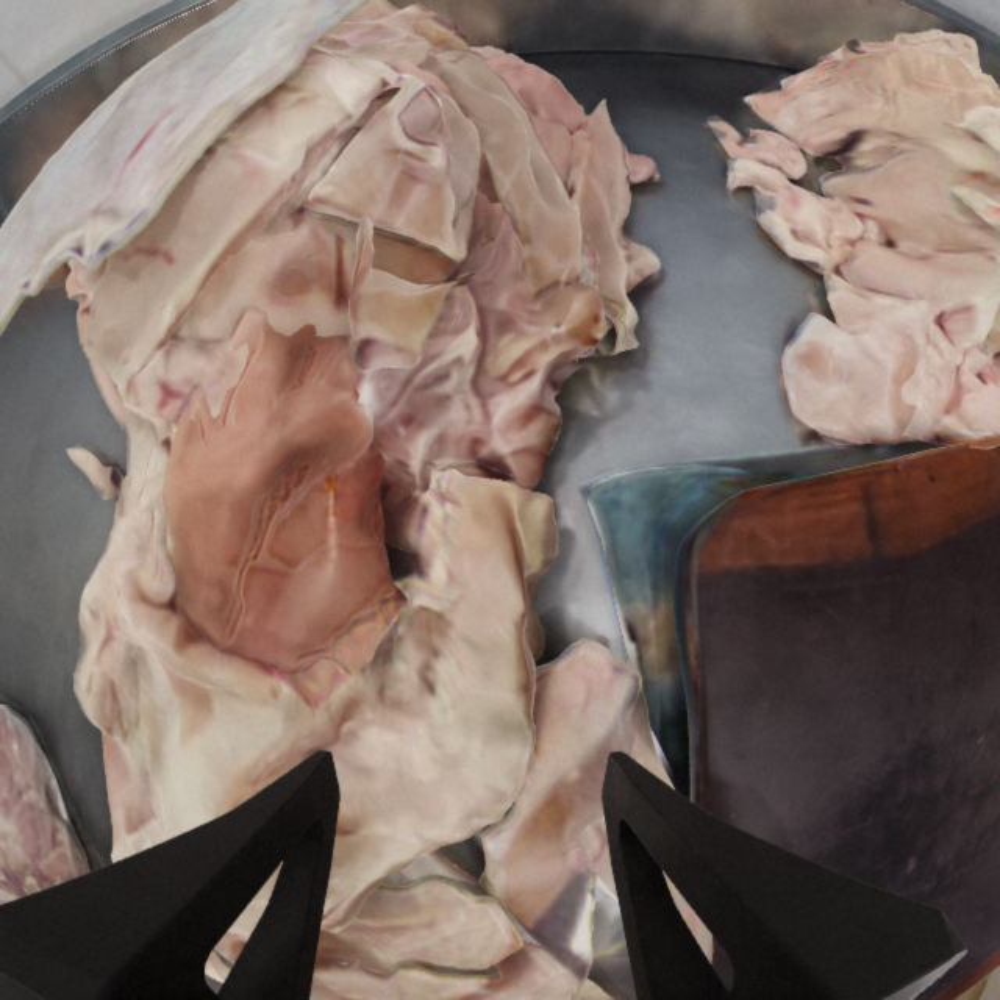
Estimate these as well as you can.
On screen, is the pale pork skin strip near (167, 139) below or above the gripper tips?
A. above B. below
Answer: A. above
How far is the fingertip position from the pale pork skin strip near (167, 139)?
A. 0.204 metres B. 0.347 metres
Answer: A. 0.204 metres
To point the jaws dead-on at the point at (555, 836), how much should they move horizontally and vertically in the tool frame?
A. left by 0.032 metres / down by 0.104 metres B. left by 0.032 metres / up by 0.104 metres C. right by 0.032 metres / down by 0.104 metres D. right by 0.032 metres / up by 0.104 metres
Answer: C. right by 0.032 metres / down by 0.104 metres
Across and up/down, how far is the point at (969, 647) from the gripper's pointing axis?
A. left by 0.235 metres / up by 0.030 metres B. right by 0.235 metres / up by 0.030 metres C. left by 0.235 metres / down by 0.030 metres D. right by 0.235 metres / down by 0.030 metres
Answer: D. right by 0.235 metres / down by 0.030 metres
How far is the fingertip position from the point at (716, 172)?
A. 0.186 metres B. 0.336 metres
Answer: B. 0.336 metres
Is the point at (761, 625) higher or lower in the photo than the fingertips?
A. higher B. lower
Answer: A. higher
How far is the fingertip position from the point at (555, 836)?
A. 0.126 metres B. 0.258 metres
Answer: A. 0.126 metres
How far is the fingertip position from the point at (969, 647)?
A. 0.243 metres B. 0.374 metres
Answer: A. 0.243 metres
